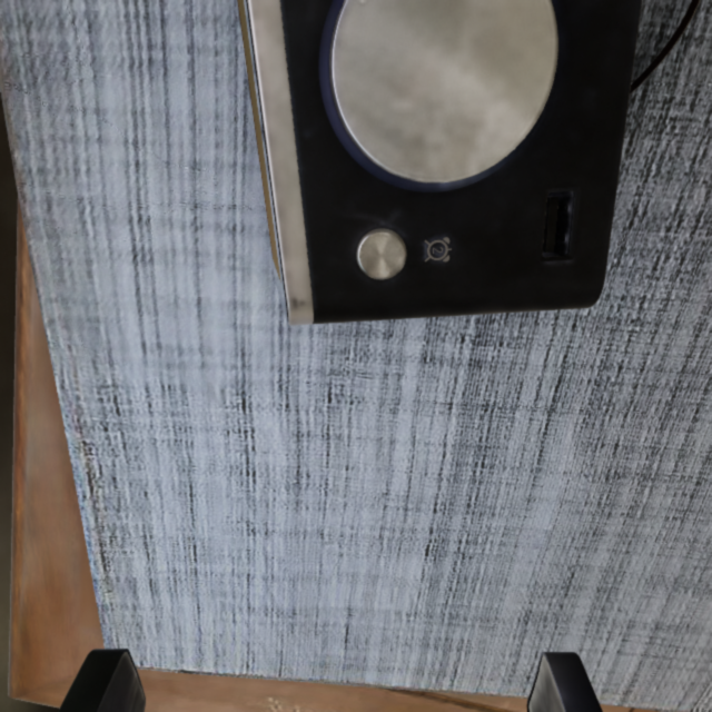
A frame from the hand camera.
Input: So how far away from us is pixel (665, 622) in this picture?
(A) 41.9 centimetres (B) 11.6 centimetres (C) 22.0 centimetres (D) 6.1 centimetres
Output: (C)
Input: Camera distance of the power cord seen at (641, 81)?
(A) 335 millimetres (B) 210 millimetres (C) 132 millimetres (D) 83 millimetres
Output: (C)
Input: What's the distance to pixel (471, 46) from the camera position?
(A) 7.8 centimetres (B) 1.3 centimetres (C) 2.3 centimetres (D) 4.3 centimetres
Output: (A)
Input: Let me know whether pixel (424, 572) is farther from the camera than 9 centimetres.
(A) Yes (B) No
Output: (A)
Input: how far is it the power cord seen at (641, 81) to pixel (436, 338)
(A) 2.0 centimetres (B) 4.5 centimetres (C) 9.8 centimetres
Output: (C)
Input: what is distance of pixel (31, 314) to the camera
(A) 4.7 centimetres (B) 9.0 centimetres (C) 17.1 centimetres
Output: (C)
